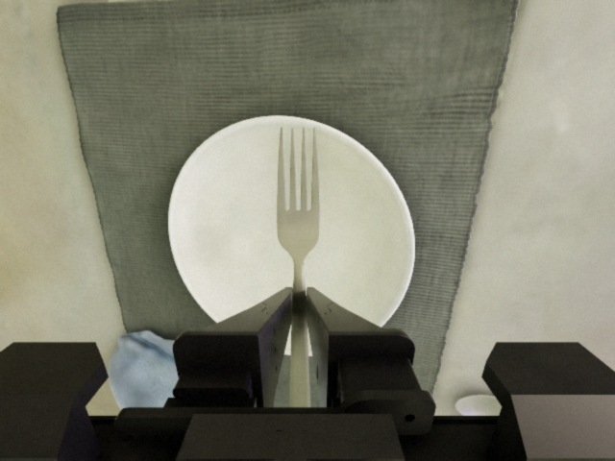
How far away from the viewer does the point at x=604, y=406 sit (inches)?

2.7 in

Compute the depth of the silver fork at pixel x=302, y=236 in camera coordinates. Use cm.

16.6 cm

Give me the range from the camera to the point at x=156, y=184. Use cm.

25.2 cm

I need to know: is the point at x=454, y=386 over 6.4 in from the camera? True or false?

true

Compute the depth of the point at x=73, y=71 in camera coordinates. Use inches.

9.1 in

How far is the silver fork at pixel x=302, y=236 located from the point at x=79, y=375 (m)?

0.112 m

